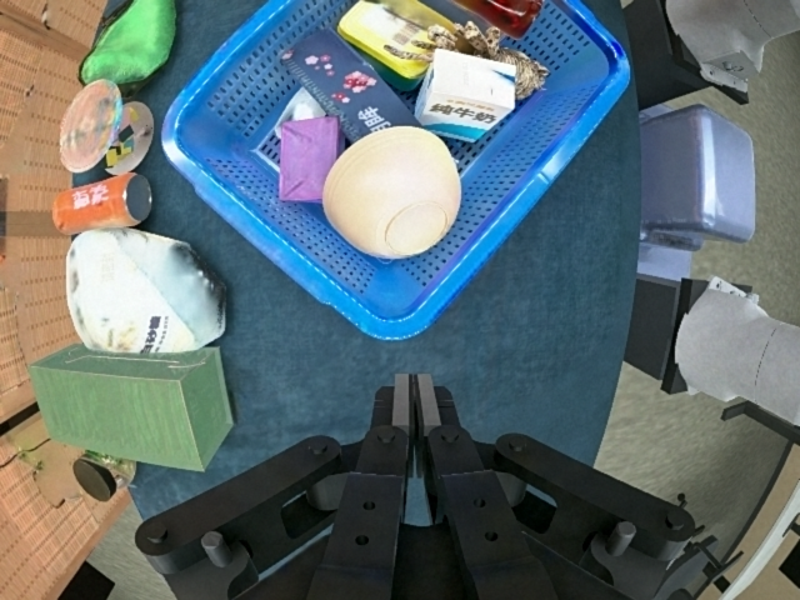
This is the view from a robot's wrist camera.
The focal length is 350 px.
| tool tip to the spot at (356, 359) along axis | 21.7cm. |
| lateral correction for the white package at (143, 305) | Left. |
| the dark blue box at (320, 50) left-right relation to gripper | Left. |
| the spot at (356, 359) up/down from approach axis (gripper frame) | Down by 8.3cm. |
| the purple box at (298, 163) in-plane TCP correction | Left by 8.6cm; up by 11.0cm. |
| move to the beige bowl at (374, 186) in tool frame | Left by 2.2cm; up by 8.6cm; forward by 12.6cm. |
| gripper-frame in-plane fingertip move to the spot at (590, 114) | Right by 15.2cm; up by 15.9cm. |
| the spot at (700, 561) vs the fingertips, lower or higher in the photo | Lower. |
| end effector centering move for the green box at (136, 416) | Left by 25.4cm; down by 10.1cm. |
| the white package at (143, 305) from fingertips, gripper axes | Left by 26.9cm; down by 1.0cm; forward by 16.7cm. |
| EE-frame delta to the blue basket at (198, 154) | Left by 16.0cm; up by 12.2cm; forward by 12.9cm. |
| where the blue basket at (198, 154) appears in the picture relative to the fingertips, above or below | Above. |
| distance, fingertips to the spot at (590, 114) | 26.6cm. |
